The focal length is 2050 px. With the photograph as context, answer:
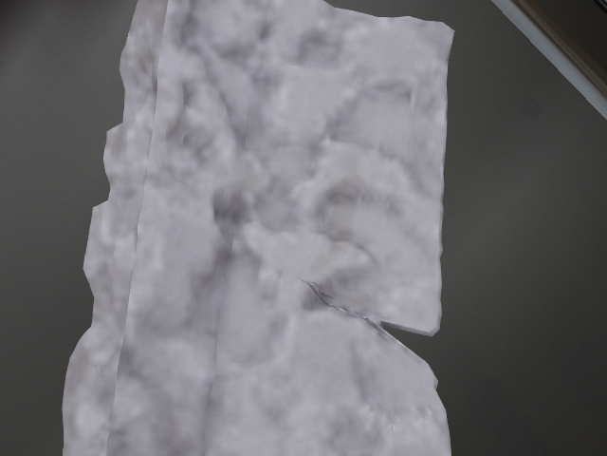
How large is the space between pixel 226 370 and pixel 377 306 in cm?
4.6

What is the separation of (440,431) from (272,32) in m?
0.130

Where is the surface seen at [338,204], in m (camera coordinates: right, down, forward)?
(0.010, -0.007, 0.575)

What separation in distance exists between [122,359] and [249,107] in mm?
96

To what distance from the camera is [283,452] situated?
54.1cm

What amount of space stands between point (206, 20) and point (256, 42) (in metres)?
0.016

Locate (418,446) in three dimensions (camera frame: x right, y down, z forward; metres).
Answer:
(0.030, 0.058, 0.540)

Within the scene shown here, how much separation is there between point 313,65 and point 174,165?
0.057m

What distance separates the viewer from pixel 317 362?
1.805 feet

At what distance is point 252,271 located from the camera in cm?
56.6

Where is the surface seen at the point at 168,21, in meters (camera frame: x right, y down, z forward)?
(-0.038, -0.058, 0.574)

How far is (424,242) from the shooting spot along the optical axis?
570mm

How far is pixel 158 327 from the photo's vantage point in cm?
54.3

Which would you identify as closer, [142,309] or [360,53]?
[142,309]

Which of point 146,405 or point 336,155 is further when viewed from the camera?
point 336,155

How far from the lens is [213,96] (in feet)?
1.884

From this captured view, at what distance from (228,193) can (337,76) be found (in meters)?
0.050

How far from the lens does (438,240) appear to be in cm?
56.8

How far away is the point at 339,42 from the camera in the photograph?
597 mm

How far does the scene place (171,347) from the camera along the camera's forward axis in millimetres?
544
